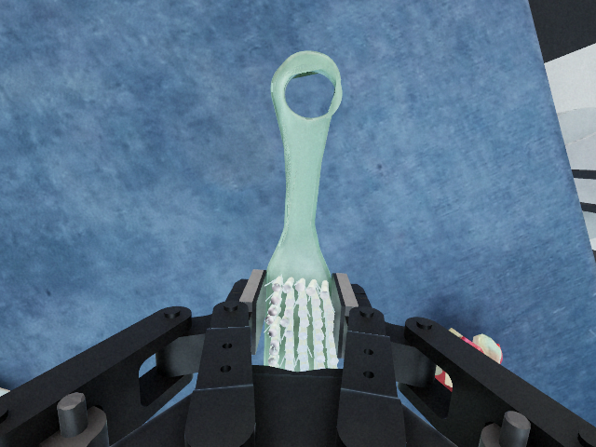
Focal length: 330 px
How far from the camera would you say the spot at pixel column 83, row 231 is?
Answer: 25.0cm.
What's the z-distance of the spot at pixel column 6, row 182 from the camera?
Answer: 24.3cm.
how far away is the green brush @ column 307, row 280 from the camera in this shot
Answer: 15.2cm.
